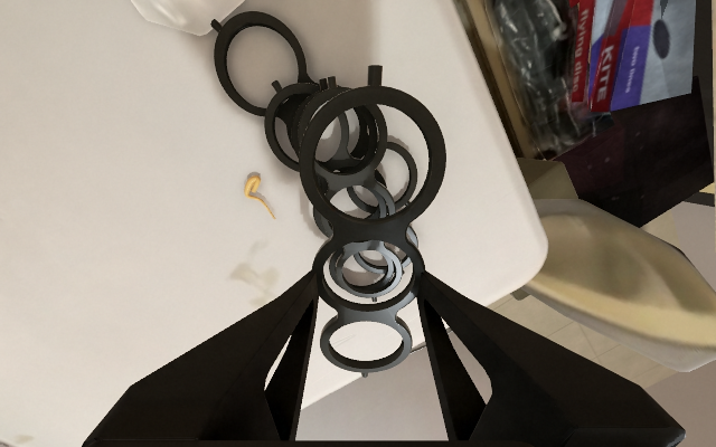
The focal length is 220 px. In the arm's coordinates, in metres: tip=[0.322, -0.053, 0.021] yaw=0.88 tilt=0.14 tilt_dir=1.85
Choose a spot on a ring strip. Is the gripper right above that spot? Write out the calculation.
Ring strip: pixel (236, 27)
Where the gripper would land: (357, 230)
Error right in the image ≈ -0.072 m
Error up in the image ≈ 0.129 m
Image right, in the arm's axes = (cos(yaw), sin(yaw)) = (cos(0.88), sin(0.88)) = (0.637, 0.771)
Image up, in the arm's axes = (-sin(yaw), cos(yaw)) = (-0.771, 0.637)
Move = error right × image right + error up × image up = -0.072 × (0.637, 0.771) + 0.129 × (-0.771, 0.637) = (-0.145, 0.027) m
Goal = tip + move = (0.322, -0.053) + (-0.145, 0.027) = (0.177, -0.026) m
Distance to move = √((-0.145)² + 0.027²) = 0.147 m
Lined up (within 0.02 m)? 0.147 ≥ 0.02, so no
